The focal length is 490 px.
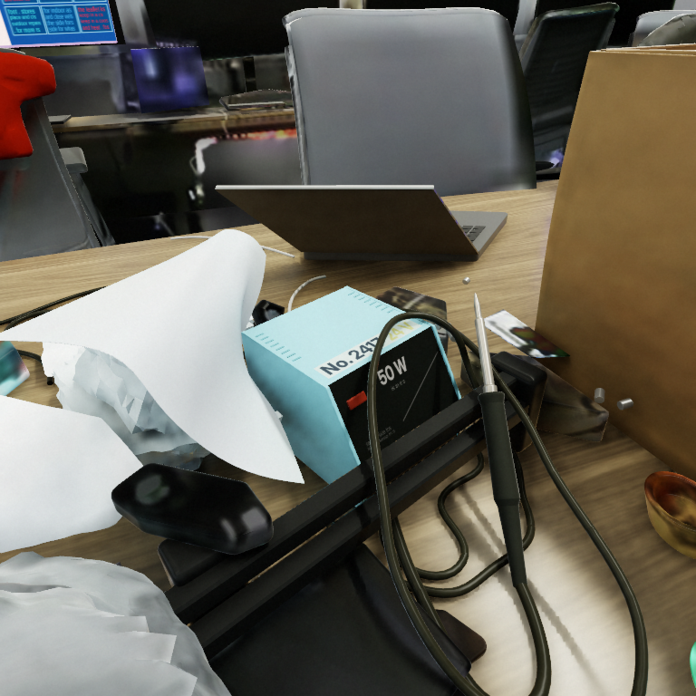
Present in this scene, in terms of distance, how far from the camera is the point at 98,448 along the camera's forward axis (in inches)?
11.11

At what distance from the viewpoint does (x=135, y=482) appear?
0.253m

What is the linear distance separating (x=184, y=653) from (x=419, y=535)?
0.691ft

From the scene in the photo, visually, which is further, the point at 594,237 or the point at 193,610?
the point at 594,237

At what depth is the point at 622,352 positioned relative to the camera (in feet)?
1.236

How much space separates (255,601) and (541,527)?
0.646ft

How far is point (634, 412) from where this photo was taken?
0.382 m

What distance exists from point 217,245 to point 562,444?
32.0 cm

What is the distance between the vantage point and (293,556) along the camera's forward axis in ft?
0.838

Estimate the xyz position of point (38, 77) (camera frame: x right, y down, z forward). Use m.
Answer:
(-0.710, -0.620, 1.117)

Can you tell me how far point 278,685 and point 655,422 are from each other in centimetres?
31.5

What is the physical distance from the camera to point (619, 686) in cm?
24.8

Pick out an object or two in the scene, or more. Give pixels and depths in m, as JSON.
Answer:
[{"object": "laptop", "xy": [427, 237], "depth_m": 0.650}, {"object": "folded black stand", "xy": [222, 597], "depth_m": 0.233}, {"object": "black cable", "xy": [460, 540], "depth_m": 0.315}, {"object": "curled white paper sheet", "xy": [178, 333], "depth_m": 0.231}, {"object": "soldering iron", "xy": [510, 492], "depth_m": 0.298}]

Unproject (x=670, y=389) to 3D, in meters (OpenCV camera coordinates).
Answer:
(0.230, 0.029, 0.347)

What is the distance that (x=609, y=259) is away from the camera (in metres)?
0.365

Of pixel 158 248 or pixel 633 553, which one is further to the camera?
pixel 158 248

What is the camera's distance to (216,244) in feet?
1.287

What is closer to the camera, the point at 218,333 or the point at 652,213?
the point at 218,333
